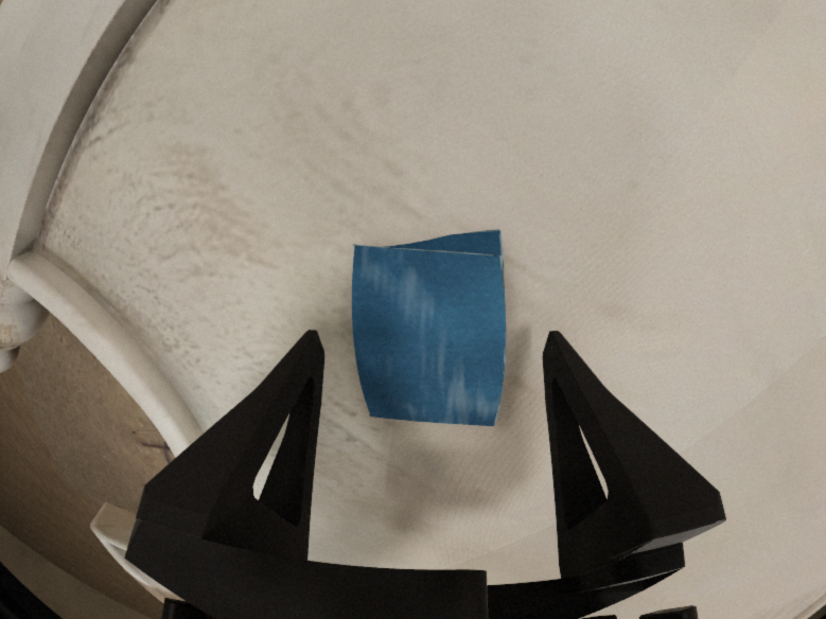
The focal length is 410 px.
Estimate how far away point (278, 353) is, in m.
0.154
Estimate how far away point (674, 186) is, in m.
0.135
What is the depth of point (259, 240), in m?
0.138
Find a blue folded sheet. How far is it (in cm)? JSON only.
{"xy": [404, 324], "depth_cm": 14.0}
